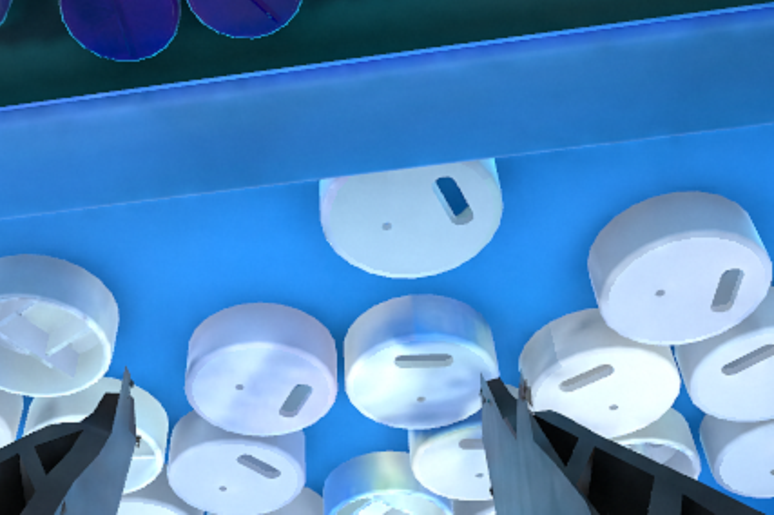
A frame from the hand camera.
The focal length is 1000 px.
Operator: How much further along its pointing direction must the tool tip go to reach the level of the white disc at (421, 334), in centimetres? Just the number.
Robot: 4.2
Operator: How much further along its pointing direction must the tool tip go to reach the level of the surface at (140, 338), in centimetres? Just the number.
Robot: 5.2
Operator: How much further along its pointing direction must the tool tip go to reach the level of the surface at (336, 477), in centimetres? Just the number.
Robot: 6.2
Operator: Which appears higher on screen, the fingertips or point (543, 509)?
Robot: the fingertips
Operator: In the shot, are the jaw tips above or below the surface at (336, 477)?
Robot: above
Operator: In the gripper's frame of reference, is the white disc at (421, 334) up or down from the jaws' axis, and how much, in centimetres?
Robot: down 2.3
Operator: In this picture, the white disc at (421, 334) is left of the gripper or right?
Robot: right
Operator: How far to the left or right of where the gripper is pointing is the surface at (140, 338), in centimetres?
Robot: left 2.6
